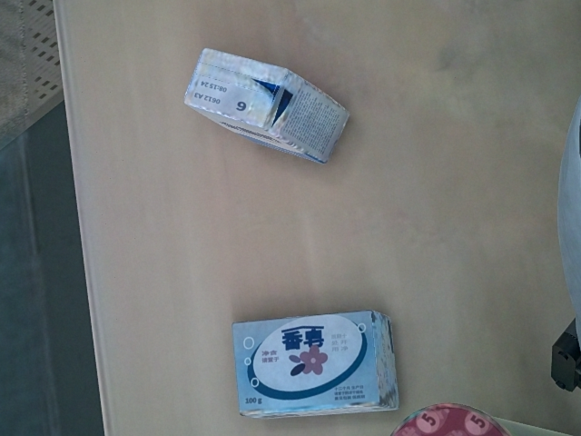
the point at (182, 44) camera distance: 99cm
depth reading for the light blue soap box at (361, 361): 84cm
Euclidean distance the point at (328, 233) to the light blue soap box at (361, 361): 11cm
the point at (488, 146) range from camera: 87cm
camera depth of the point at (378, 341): 84cm
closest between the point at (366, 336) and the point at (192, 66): The point at (366, 336)
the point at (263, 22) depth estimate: 96cm
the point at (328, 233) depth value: 90cm
